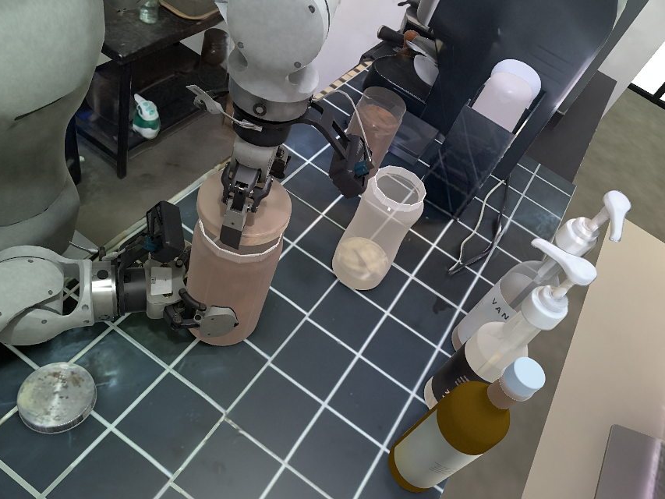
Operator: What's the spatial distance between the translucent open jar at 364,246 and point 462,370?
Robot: Roughly 232 mm in a straight line.
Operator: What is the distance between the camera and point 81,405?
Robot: Looks like 634 mm.
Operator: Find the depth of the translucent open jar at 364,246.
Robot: Its depth is about 797 mm.
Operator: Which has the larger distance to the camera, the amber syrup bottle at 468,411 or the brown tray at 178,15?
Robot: Looks like the brown tray.
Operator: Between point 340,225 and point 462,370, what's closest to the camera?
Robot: The closer one is point 462,370.
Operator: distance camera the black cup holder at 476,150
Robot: About 937 mm.
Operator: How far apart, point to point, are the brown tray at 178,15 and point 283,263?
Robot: My estimate is 1338 mm.
